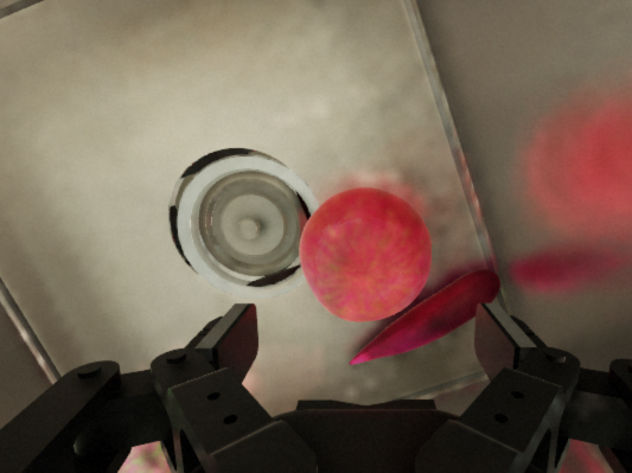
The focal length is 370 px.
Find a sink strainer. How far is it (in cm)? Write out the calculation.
Position in the image: (247, 232)
Opposite edges: (238, 273), (263, 173)
Size in pixels = √((263 - 238)² + (273 - 173)²) = 103 px
Actual size ≈ 8.1 cm
Distance from the camera = focal length × actual size / size in pixels = 370 × 8.1 / 103 = 29.1 cm
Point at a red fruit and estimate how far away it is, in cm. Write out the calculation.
Position in the image: (342, 247)
Opposite edges: (336, 194), (396, 312)
Size in pixels = √((396 - 336)² + (312 - 194)²) = 132 px
Actual size ≈ 8.1 cm
Distance from the camera = focal length × actual size / size in pixels = 370 × 8.1 / 132 = 22.7 cm
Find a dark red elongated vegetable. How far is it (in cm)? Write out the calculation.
Position in the image: (438, 318)
Opposite edges: (367, 361), (499, 277)
Size in pixels = √((499 - 367)² + (361 - 277)²) = 156 px
Actual size ≈ 11.5 cm
Distance from the camera = focal length × actual size / size in pixels = 370 × 11.5 / 156 = 27.3 cm
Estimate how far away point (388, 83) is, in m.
0.256
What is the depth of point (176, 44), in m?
0.249
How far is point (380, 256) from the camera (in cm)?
20.6
